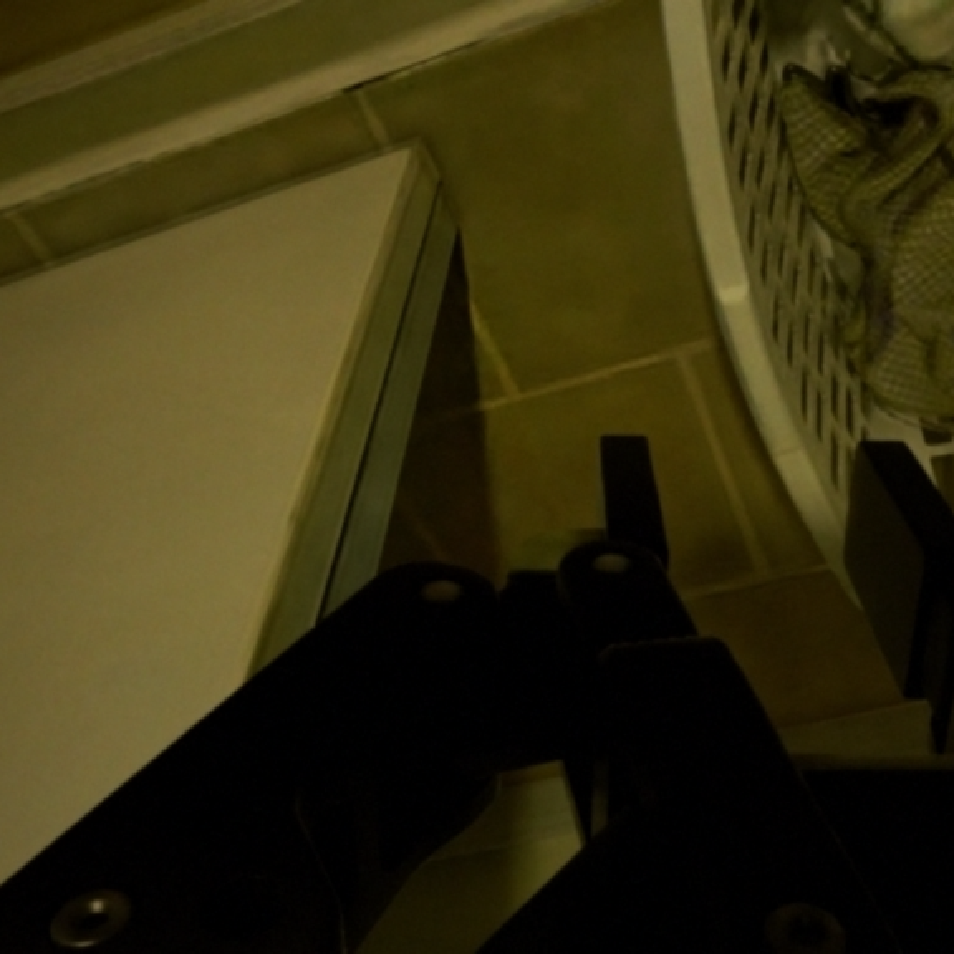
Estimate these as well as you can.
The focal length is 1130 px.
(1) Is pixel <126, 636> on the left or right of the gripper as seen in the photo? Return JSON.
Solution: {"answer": "left"}
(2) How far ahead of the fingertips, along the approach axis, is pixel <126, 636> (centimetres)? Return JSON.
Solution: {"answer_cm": 28.5}
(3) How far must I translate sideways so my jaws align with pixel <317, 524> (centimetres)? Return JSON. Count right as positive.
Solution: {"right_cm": -15.4}
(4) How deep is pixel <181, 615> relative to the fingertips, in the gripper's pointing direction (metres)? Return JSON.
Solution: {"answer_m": 0.287}
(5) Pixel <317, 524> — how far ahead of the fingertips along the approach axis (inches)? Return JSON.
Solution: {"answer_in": 13.4}
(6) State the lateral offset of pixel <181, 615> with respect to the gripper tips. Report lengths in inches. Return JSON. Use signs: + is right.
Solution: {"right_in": -8.1}
